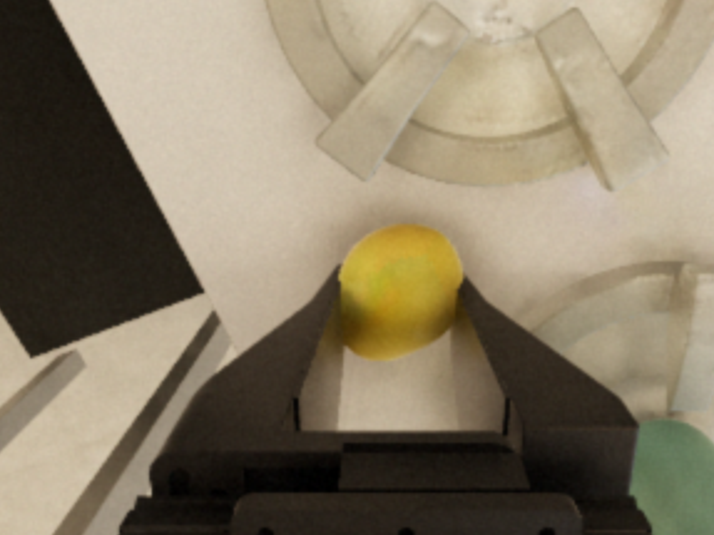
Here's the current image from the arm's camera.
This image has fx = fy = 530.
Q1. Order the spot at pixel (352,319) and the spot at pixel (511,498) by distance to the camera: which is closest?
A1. The spot at pixel (511,498)

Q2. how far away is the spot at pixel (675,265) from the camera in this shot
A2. 167 mm

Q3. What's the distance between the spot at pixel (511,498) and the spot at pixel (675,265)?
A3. 125 mm

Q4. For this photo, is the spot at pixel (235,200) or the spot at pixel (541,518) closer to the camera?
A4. The spot at pixel (541,518)

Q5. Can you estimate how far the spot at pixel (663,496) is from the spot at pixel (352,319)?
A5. 99 mm

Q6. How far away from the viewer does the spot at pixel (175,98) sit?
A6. 161 mm

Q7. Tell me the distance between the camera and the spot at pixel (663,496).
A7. 149 mm

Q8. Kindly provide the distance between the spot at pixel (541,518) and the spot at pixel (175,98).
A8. 145 mm

